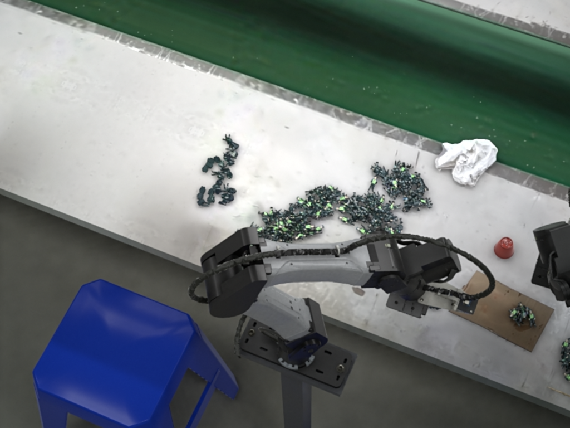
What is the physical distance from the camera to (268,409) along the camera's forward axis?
264.0 centimetres

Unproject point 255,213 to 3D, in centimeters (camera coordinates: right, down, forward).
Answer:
(-5.8, -0.1, 207.5)

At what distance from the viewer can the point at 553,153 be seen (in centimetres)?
213.2

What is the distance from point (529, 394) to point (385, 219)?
0.424 metres

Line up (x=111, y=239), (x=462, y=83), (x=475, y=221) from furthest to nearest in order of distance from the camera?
1. (x=111, y=239)
2. (x=462, y=83)
3. (x=475, y=221)

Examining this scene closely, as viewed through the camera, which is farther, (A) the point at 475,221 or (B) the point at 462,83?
(B) the point at 462,83

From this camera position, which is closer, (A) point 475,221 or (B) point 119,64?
(A) point 475,221

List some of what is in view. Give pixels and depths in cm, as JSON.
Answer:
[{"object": "white cloth rag", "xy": [470, 164], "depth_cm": 209.4}, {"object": "blue stool", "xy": [113, 358], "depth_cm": 223.4}]

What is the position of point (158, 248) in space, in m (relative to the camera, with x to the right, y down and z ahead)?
(-0.244, 0.067, 2.042)

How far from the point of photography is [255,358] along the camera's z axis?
6.327ft

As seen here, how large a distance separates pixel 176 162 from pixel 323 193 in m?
0.306

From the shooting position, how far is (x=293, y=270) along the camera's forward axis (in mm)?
1575

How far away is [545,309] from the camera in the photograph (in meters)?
1.960

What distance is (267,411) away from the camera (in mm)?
2638

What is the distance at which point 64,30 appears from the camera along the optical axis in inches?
90.72

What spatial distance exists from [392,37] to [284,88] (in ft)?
0.886

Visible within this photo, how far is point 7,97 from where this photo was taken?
2.222 m

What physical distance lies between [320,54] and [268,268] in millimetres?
832
